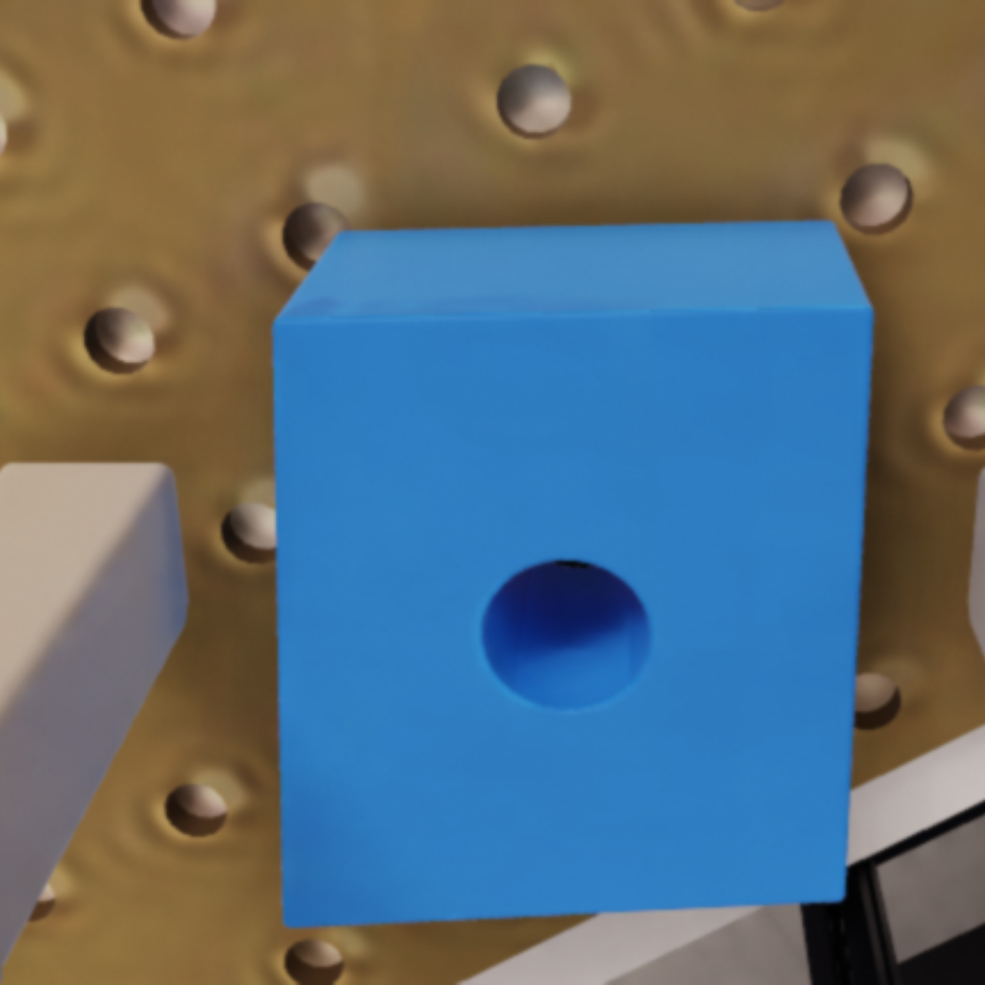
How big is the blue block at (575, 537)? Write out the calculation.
Actual size: about 6.7 cm
Edges: (570, 225), (582, 914)
Size in the image = sqrt((582 - 570)^2 + (914 - 225)^2) = 689 px
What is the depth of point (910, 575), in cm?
18.6
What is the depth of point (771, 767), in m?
0.157
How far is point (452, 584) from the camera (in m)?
0.151
